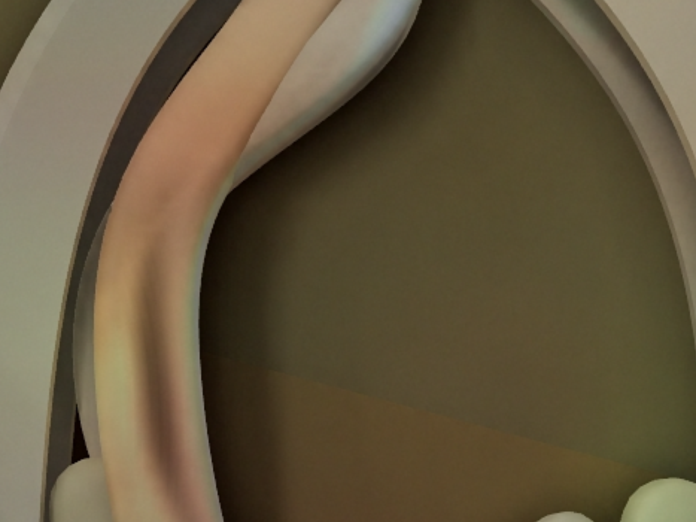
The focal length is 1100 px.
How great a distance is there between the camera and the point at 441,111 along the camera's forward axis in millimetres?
98

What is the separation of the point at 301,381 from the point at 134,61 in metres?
0.03

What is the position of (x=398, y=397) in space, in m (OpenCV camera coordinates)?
(0.004, 0.011, 0.091)

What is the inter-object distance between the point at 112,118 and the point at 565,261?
3.9cm

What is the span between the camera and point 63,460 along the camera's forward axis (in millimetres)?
89

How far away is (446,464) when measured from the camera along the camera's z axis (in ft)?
0.29

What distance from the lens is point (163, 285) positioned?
84 millimetres

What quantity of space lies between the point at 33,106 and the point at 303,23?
2.3 cm

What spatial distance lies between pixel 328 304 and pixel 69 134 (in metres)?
0.03

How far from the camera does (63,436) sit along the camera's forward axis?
0.09 m

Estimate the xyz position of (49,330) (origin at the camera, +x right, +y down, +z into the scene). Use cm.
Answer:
(-2.2, 0.5, 8.3)

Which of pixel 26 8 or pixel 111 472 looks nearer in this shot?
pixel 111 472

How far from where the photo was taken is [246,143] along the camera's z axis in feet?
0.30

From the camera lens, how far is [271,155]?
0.309 feet

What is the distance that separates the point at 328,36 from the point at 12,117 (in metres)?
0.03

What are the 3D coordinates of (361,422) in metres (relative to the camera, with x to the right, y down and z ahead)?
(0.001, 0.013, 0.091)

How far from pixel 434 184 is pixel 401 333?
0.044ft

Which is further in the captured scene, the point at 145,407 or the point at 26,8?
the point at 26,8

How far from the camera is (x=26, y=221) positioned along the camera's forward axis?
8.5 centimetres

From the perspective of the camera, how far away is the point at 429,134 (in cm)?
9.7
